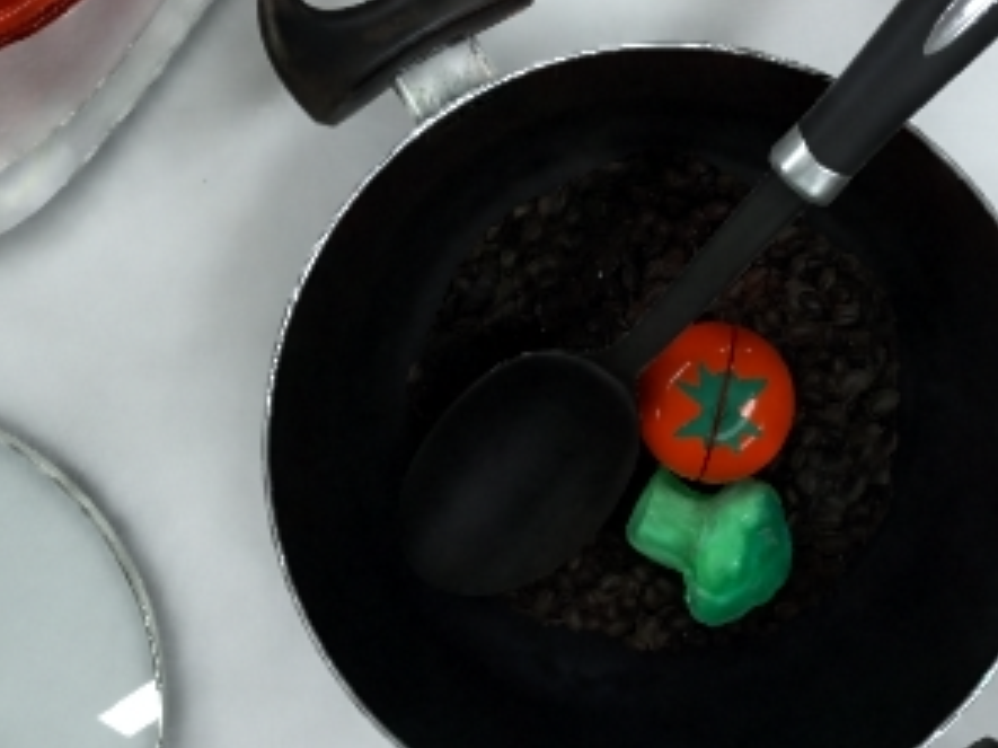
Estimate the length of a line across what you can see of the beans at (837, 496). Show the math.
Actual size ~ 4.1 cm
Edge pixels: (827, 554), (845, 453)
Apparent size = sqrt((845 - 827)**2 + (554 - 453)**2) = 103 px
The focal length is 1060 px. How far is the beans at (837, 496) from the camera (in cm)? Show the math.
Depth = focal length * actual size / apparent size = 1060 * 4.1 / 103 = 42.2 cm
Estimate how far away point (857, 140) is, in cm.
30.4
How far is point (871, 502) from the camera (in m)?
0.421
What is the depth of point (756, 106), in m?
0.382
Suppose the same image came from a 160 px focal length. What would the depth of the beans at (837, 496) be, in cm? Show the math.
Depth = focal length * actual size / apparent size = 160 * 4.1 / 103 = 6.4 cm
